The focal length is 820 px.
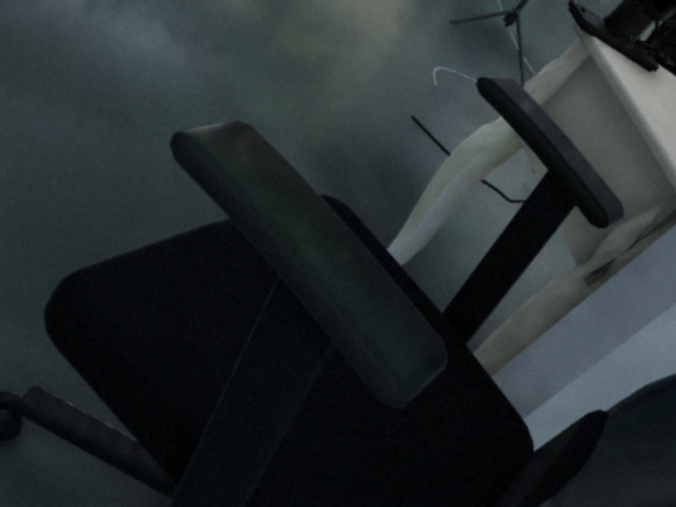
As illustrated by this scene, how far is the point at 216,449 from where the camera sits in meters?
0.69

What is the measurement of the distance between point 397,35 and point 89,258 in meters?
1.86

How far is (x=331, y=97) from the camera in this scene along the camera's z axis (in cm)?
237.9

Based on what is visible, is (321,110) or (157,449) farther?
(321,110)

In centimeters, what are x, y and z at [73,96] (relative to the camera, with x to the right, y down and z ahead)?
(-54.5, -32.4, 171.7)

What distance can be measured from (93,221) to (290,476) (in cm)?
87.9

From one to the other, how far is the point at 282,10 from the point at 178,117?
0.84 m

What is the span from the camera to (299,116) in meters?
2.20

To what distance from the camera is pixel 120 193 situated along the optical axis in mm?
1606

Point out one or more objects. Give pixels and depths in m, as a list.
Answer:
- black office chair (182, 327): 0.840 m

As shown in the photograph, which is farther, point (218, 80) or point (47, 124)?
point (218, 80)

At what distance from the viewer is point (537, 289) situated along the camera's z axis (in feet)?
7.69

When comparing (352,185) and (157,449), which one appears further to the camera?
(352,185)

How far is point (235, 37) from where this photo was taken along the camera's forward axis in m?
2.28

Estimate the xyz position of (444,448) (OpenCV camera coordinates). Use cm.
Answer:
(12.3, 22.5, 94.5)

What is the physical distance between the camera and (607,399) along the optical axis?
1245 mm

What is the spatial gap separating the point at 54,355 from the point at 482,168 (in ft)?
2.68

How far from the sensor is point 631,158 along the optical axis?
123.1 cm
